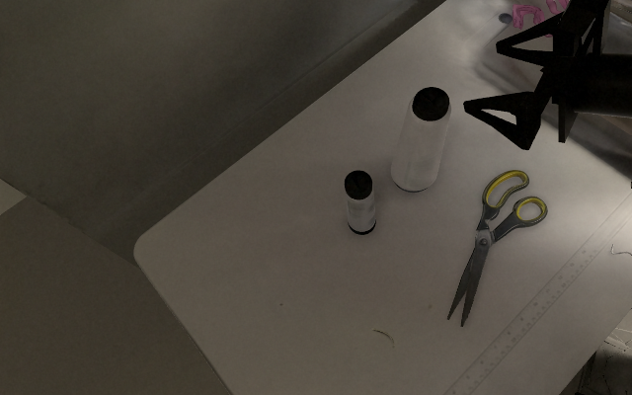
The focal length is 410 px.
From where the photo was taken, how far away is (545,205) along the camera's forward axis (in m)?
0.60

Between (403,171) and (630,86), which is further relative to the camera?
(403,171)

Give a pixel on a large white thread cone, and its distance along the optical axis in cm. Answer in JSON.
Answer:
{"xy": [434, 122], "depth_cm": 50.0}

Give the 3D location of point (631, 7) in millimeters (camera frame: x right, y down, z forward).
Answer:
(457, -275, 596)

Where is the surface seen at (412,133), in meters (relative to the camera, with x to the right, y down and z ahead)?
(0.123, -0.082, 0.528)

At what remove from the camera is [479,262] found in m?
0.58

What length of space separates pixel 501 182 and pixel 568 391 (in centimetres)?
62.5

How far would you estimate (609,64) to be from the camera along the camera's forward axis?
0.37 m

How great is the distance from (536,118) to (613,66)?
0.08m

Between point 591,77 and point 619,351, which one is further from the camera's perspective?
point 619,351

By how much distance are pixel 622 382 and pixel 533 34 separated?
0.85 m

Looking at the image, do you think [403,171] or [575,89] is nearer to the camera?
[575,89]

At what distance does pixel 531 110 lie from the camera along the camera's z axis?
0.38m

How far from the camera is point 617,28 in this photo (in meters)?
0.61

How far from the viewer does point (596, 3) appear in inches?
12.96

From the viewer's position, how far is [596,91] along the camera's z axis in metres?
0.38

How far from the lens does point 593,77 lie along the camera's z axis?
0.38 m

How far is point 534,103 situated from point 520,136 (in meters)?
0.05
